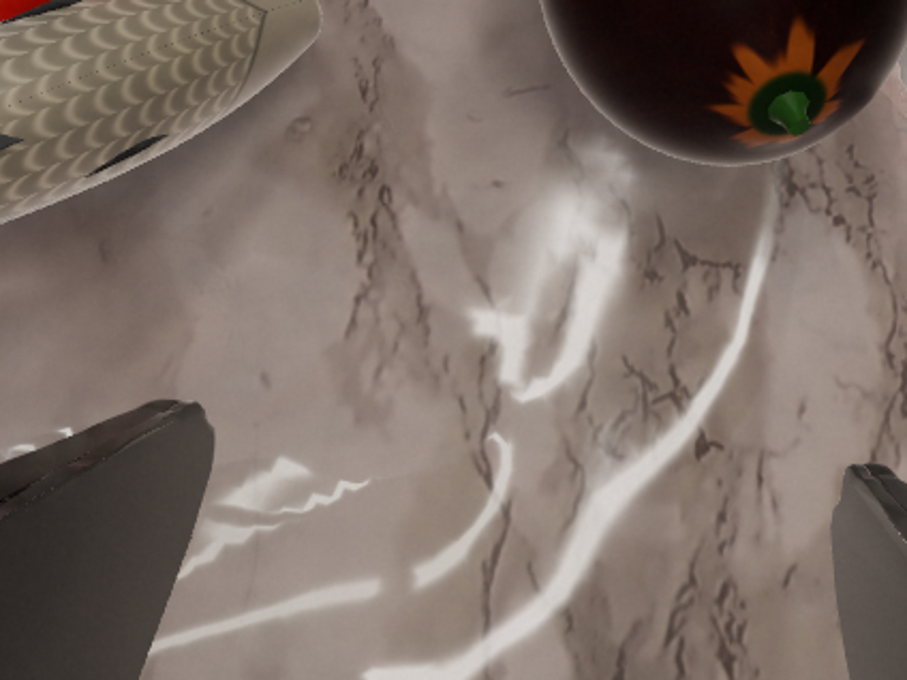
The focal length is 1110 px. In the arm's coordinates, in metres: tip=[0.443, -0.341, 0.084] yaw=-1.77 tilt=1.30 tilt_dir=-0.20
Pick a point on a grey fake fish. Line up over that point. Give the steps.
Grey fake fish: at (86, 93)
Going straight down, the gripper lands at: (518, 570)
Offset right in the image ≈ -0.078 m
Offset up in the image ≈ 0.061 m
Image right, in the arm's axes = (cos(yaw), sin(yaw)) = (cos(-1.77), sin(-1.77)) = (-0.198, -0.980)
Image up, in the arm's axes = (-sin(yaw), cos(yaw)) = (0.980, -0.198)
Move = offset right × image right + offset up × image up = -0.078 × (-0.198, -0.980) + 0.061 × (0.980, -0.198) = (0.075, 0.064) m
New position = tip + move = (0.443, -0.341) + (0.075, 0.064) = (0.518, -0.277) m
Length of the move = √(0.075² + 0.064²) = 0.099 m
Already lined up (within 0.02 m)? 0.099 ≥ 0.02, so no
